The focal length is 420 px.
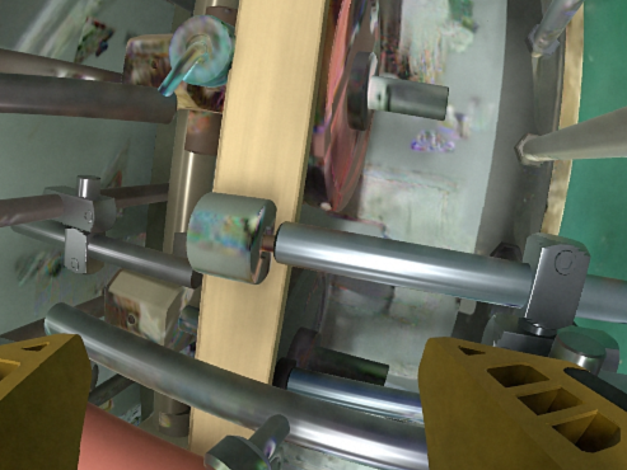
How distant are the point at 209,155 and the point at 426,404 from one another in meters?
0.407

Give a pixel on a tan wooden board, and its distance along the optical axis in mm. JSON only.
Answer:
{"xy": [293, 65], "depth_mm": 236}

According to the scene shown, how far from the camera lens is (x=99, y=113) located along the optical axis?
23.0 centimetres

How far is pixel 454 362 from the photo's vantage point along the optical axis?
0.082 meters

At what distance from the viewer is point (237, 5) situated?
0.426 m

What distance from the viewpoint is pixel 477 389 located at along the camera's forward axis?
0.230ft

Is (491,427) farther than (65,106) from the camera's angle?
No

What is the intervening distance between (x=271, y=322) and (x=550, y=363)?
0.209 meters

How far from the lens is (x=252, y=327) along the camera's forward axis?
27.3cm

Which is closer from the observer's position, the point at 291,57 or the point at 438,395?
the point at 438,395

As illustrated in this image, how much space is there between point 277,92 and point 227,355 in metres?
0.179

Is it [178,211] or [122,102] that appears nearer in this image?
[122,102]

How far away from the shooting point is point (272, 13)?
23.4 cm

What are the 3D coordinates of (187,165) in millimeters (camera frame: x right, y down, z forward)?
(-138, -76, 445)

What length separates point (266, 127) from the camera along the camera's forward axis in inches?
9.75

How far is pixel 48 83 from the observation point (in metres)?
0.202

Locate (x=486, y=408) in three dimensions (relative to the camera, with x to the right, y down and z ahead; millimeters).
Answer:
(31, 30, 66)

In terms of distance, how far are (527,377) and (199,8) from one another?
0.469 metres
